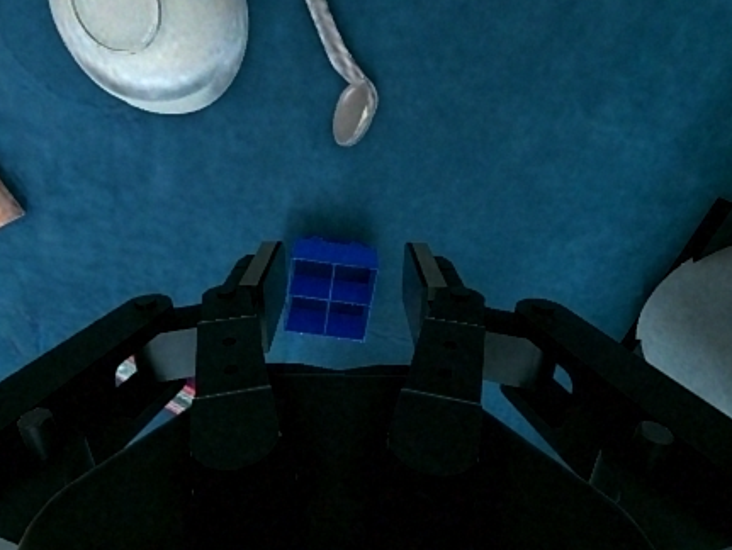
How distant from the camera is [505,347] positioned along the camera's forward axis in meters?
0.109

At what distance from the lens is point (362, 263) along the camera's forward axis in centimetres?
32.3

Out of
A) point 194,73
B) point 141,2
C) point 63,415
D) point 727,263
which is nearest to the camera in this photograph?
point 63,415

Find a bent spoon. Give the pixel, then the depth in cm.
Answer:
(362, 92), 31.8 cm

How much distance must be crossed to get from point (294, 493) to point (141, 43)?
0.271 meters

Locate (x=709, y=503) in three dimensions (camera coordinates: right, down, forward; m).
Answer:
(0.050, 0.034, 0.069)

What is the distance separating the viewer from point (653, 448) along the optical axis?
73mm

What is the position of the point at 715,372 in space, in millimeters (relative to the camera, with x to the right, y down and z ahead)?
(243, 70, 333)

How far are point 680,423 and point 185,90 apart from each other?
0.299 meters

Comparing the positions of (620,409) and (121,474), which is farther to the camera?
(620,409)

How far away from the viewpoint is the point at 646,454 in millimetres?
73

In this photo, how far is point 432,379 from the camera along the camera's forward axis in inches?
2.95

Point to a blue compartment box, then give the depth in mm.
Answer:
(326, 282), 356 mm

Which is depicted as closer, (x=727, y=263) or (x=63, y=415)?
(x=63, y=415)

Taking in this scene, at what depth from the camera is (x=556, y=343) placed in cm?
9.6

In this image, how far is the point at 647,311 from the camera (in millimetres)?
388

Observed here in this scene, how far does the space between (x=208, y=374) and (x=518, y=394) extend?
7.4cm

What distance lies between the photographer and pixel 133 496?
0.191 feet

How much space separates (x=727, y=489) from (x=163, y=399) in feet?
0.355
